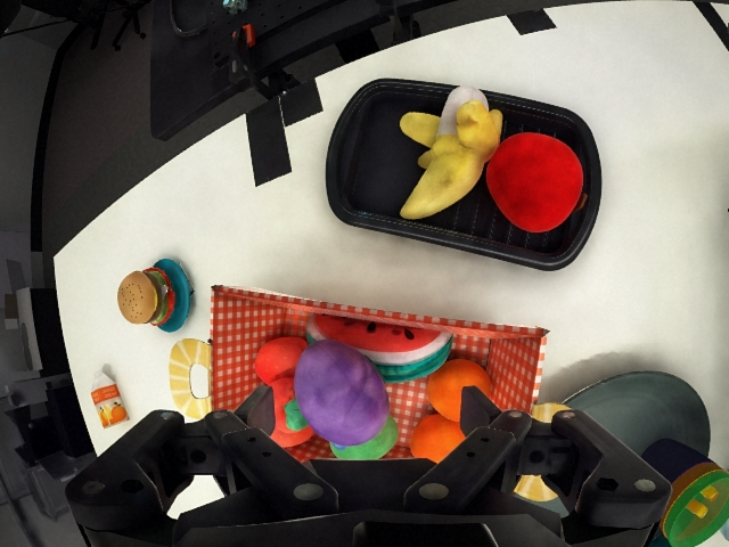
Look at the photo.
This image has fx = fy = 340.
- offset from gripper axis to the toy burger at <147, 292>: left by 264 millimeters and up by 39 millimeters
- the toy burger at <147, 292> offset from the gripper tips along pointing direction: 194 millimeters
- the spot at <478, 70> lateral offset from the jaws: right by 119 millimeters
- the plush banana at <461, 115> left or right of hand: right
